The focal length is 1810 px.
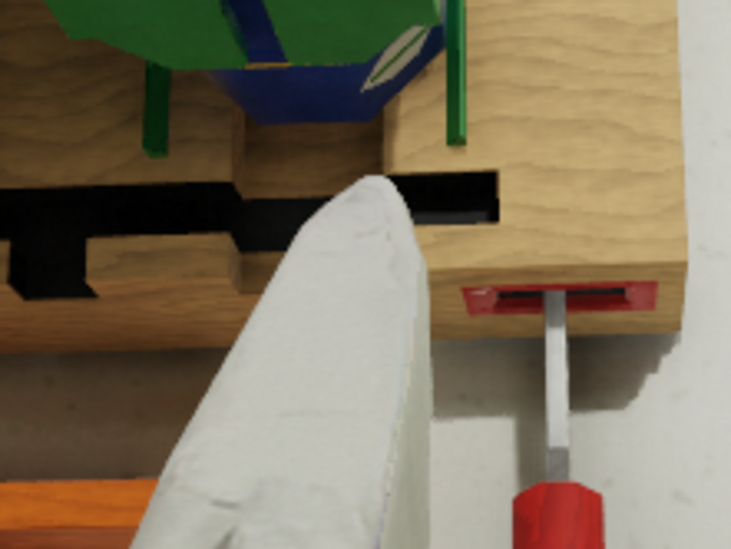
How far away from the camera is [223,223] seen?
0.381 meters

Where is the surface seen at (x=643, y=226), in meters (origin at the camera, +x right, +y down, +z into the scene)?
(0.055, -0.010, 0.356)

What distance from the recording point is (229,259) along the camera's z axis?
1.206 ft

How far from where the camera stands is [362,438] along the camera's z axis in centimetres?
10.2

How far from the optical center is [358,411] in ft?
0.342

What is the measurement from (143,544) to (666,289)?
0.931 feet

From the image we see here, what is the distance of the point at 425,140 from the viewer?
0.368 m

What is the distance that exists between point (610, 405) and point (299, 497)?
1.000ft

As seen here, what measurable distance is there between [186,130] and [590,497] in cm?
11.1

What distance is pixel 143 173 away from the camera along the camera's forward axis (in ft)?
1.228

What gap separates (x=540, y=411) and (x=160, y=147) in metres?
0.101

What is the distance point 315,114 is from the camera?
367mm

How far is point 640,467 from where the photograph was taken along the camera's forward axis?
15.41 inches

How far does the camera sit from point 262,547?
94mm

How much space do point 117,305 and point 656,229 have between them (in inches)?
4.46

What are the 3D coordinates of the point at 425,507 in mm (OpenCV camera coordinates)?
(4, 15, 113)

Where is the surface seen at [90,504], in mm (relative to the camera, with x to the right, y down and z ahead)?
(-56, 47, 374)
